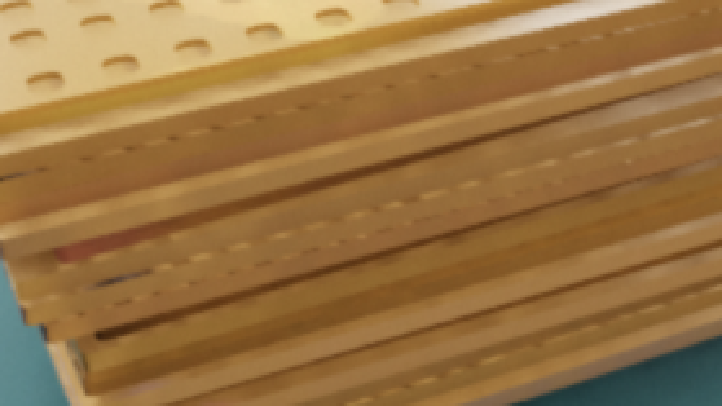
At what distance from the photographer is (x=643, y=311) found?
64.7 centimetres

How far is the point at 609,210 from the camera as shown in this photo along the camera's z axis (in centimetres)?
61.7

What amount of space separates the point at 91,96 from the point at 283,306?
100 millimetres

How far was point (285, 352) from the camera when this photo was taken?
1.937 ft

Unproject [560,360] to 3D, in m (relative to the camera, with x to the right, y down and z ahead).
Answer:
(0.078, 0.062, 0.638)

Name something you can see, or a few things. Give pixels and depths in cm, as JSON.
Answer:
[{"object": "golden-brown tray", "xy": [492, 187], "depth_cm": 58.7}]

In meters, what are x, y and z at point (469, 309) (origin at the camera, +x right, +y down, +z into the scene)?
(0.041, 0.040, 0.612)

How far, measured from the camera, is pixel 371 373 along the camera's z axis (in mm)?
608

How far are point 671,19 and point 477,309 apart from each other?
12.9cm

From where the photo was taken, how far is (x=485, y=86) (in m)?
0.579

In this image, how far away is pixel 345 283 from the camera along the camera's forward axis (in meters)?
0.585

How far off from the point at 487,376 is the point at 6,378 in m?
0.198

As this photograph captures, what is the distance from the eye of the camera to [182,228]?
0.557 meters

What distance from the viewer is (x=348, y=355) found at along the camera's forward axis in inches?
24.07
